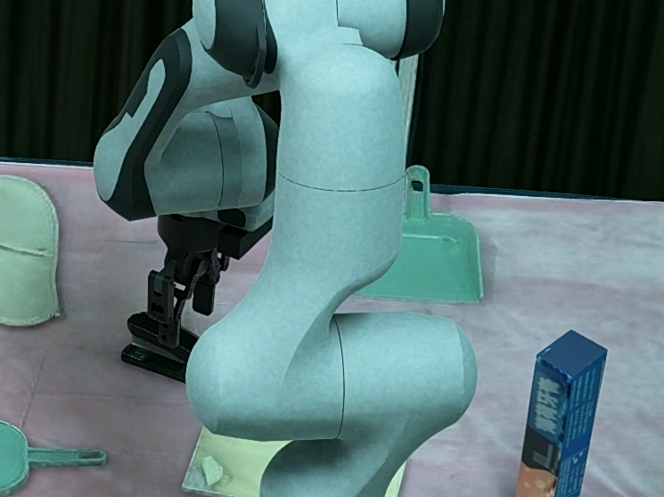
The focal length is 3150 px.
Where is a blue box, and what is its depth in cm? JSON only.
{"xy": [554, 380], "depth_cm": 304.5}
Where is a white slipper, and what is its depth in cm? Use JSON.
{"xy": [23, 233], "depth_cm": 352.8}
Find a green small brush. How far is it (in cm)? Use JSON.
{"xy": [15, 459], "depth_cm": 320.3}
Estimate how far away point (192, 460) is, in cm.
321.8
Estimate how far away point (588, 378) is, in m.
3.049
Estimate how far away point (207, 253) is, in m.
3.255
